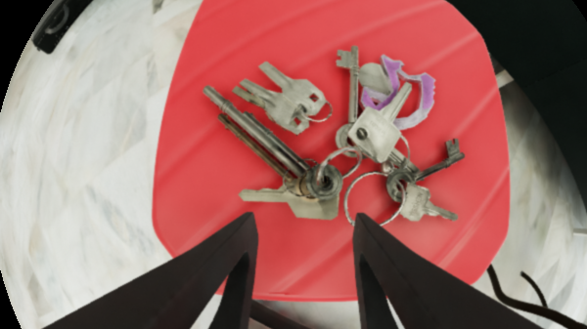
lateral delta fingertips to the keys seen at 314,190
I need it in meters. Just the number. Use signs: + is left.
-0.004
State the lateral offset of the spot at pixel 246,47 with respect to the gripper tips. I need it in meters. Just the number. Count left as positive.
0.042
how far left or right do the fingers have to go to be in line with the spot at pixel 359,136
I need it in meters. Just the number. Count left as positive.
-0.029
